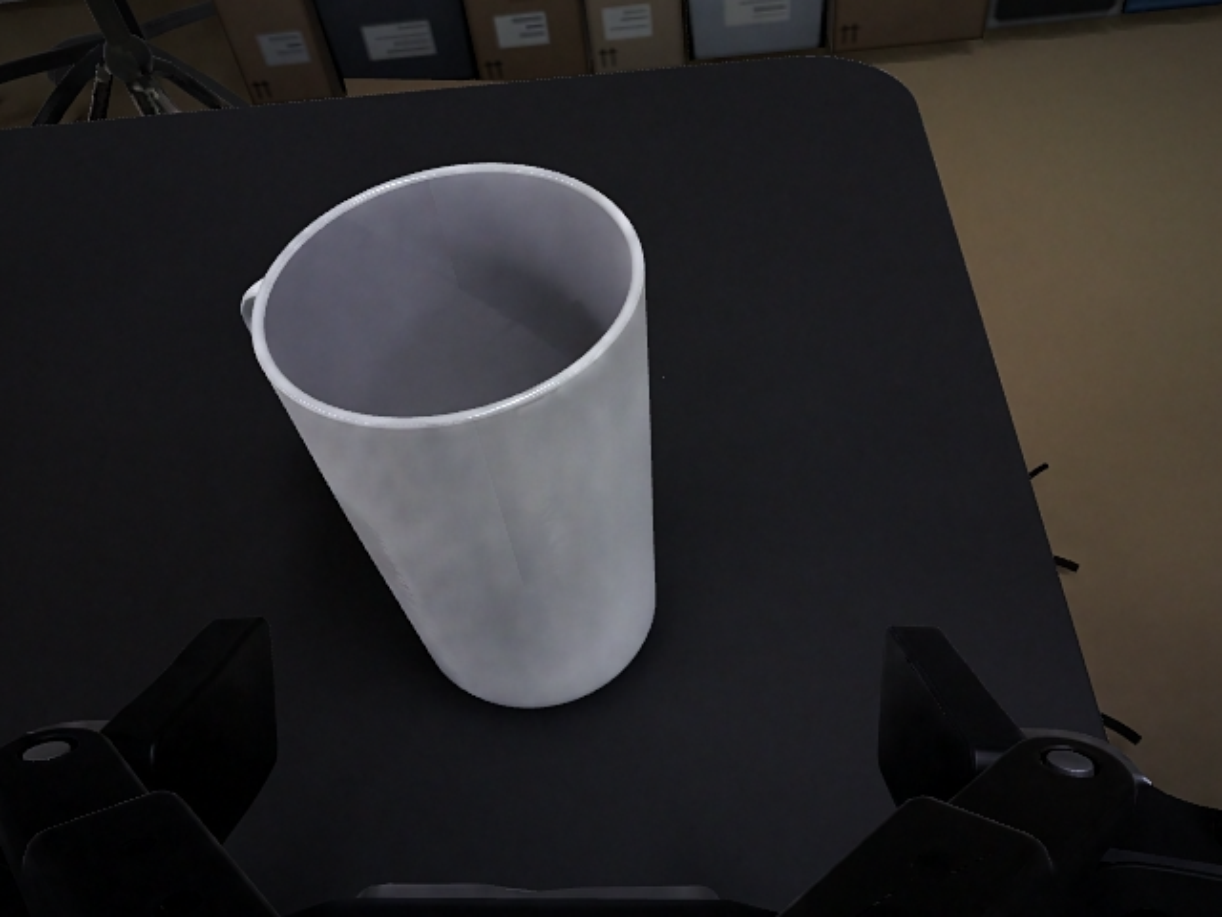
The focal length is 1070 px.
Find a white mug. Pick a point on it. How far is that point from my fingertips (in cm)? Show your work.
Where the fingertips would meet: at (579, 647), depth ≈ 16.3 cm
White mug: at (520, 386), depth ≈ 30.0 cm
Ahead = object depth - fingertip depth = 30.0 - 16.3 = 13.7 cm
Right of the fingertips ≈ -2.1 cm
Down from the fingertips ≈ -4.9 cm
Distance = √(ahead² + right² + down²) = √(13.7² + (-2.1)² + (-4.9)²) = 14.7 cm
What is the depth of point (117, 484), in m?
0.37
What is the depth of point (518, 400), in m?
0.20
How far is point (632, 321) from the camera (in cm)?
21.4
